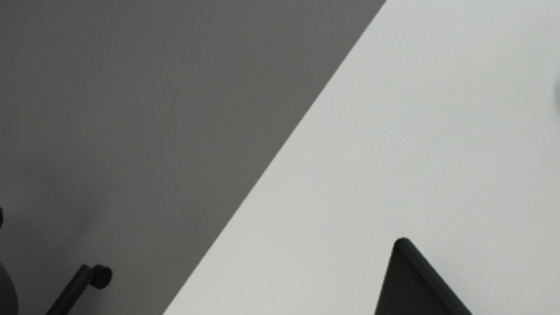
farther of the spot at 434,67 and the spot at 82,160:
The spot at 82,160
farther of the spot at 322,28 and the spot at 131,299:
The spot at 322,28
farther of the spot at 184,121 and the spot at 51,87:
The spot at 51,87
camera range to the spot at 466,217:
53 cm
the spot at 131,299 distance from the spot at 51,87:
87 cm
